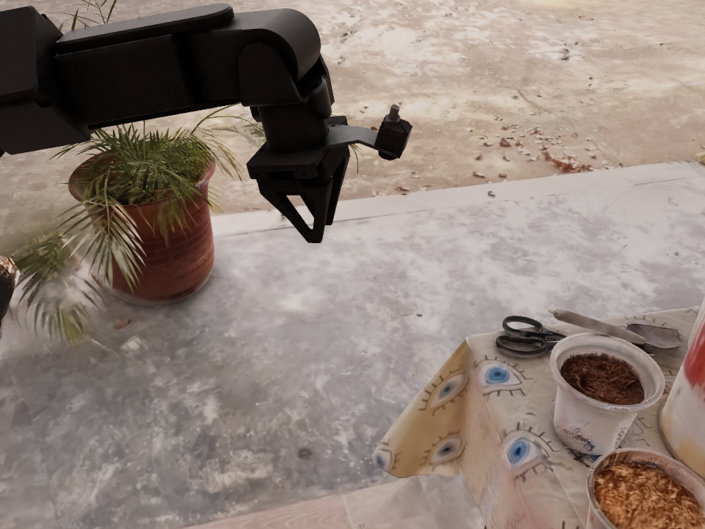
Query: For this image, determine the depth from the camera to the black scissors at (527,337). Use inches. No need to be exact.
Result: The black scissors at (527,337) lie at roughly 37 in from the camera.
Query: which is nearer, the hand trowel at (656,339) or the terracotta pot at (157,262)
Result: Measured from the camera, the closer of the hand trowel at (656,339) and the terracotta pot at (157,262) is the hand trowel.
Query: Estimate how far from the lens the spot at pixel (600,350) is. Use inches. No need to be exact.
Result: Looking through the camera, the spot at pixel (600,350) is about 32 in away.
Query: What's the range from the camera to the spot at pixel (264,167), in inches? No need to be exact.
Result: Seen from the camera, the spot at pixel (264,167) lies at a depth of 23 in.
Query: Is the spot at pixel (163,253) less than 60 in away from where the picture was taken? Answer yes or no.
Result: No
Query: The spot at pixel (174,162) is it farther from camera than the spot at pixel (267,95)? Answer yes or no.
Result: Yes
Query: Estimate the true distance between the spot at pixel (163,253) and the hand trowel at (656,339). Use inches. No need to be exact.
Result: As the crow flies, the spot at pixel (163,253) to the hand trowel at (656,339) is 62 in.
